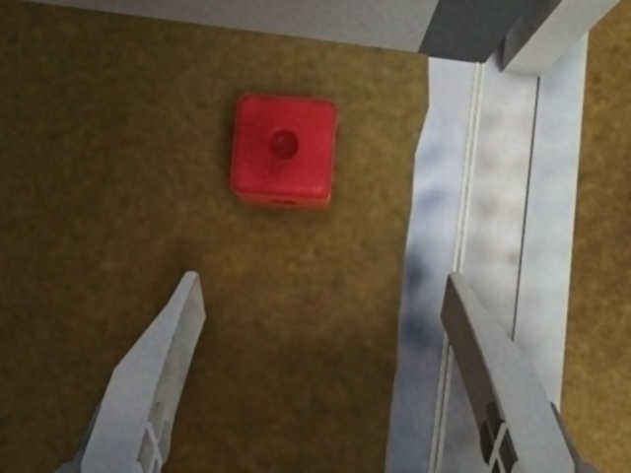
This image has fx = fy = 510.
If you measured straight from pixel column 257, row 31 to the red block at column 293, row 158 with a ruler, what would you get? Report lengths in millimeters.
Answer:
72 millimetres
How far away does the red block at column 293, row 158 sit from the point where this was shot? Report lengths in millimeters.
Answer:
166 millimetres
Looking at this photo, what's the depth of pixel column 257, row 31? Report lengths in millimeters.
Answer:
205 millimetres
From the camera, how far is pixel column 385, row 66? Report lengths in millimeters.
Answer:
204 millimetres
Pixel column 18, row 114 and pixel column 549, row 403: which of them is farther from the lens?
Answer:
pixel column 18, row 114
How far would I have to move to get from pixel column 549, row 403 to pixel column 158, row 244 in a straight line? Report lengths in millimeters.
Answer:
144 millimetres
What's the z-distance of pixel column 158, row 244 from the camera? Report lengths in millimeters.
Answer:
197 millimetres
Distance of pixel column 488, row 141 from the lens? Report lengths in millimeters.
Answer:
202 millimetres
